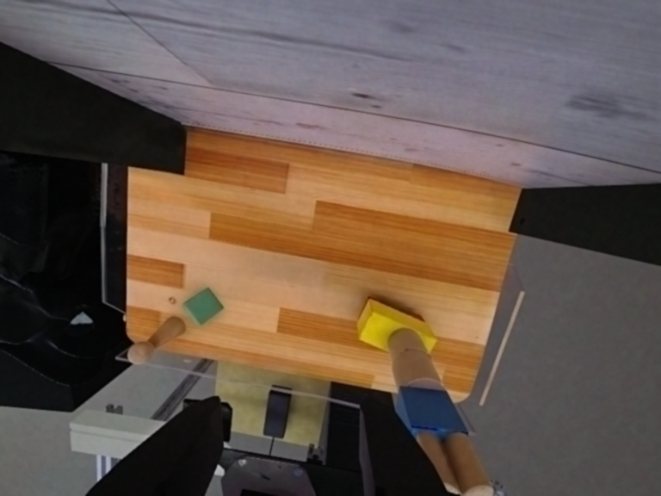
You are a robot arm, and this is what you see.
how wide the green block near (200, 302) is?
The green block near (200, 302): about 1.3 inches.
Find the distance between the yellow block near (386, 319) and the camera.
Close to 8.5 inches.
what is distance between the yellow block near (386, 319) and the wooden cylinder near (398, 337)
About 0.7 inches.
